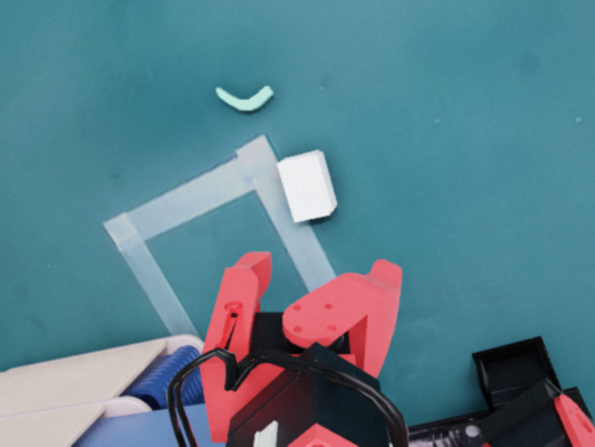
the white block @ (307, 192) depth value:
24 cm
farthest of pixel (370, 77) and pixel (202, 150):
pixel (202, 150)
pixel (413, 50) observed depth:
22 cm
the white block @ (307, 192) to pixel (563, 422) straight line:
15 cm
camera distance pixel (54, 381) minus pixel (243, 88):
5 cm
depth of pixel (563, 422):
18 cm
